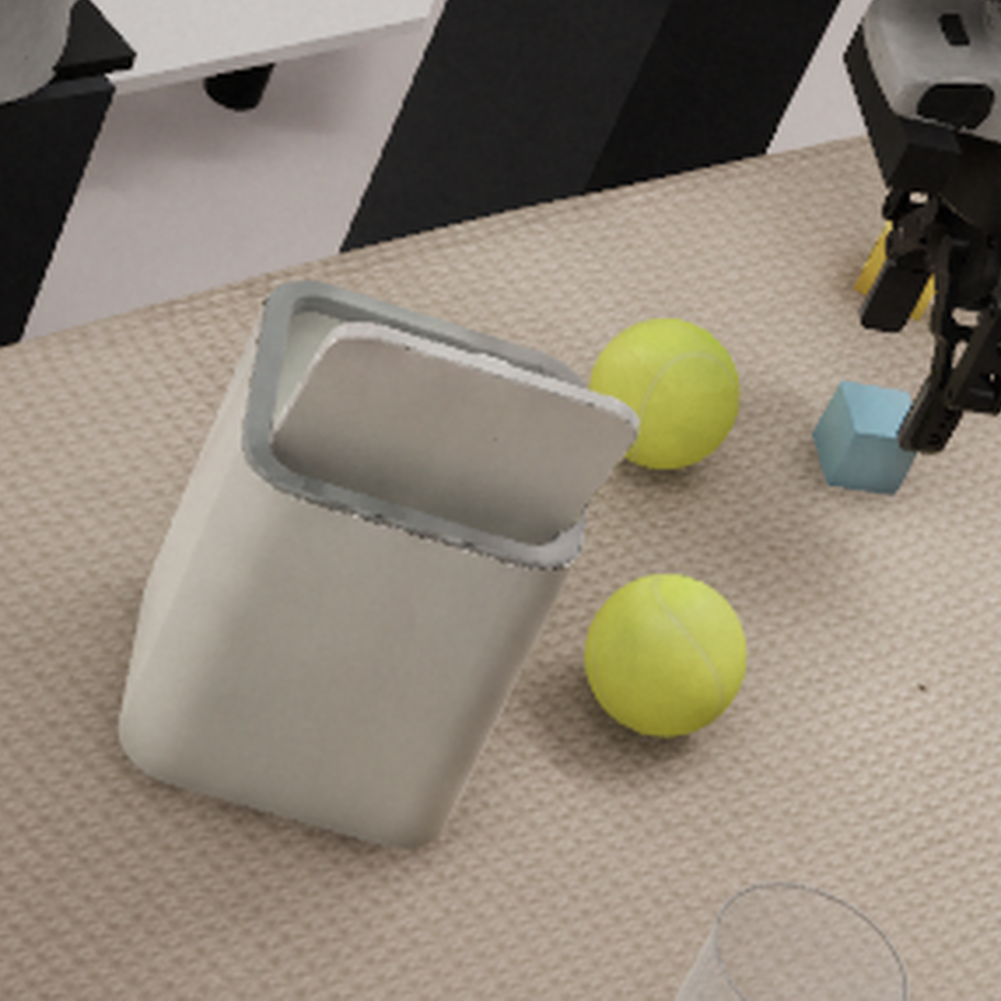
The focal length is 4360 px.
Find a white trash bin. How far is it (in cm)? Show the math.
Position in the image: (337, 463)
Edges: (264, 811), (467, 329)
Size in pixels = sqrt((467 - 264)^2 + (811 - 329)^2) = 523 px
Real size: about 20.2 cm
Distance from the camera = focal length * real size / size in pixels = 4360 * 20.2 / 523 = 168.4 cm
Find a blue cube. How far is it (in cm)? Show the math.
Position in the image: (862, 456)
Edges: (857, 489), (874, 385)
Size in pixels = sqrt((874 - 857)^2 + (489 - 385)^2) = 105 px
Real size: about 4.8 cm
Distance from the camera = focal length * real size / size in pixels = 4360 * 4.8 / 105 = 199.3 cm
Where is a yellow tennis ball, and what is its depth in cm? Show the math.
Position in the image: (638, 666)
Edges: (665, 574), (665, 738)
Size in pixels = 738 - 574 = 164 px
Real size: about 6.8 cm
Distance from the camera = focal length * real size / size in pixels = 4360 * 6.8 / 164 = 180.8 cm
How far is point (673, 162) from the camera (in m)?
2.39
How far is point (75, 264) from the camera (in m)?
2.99
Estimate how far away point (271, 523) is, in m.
1.61
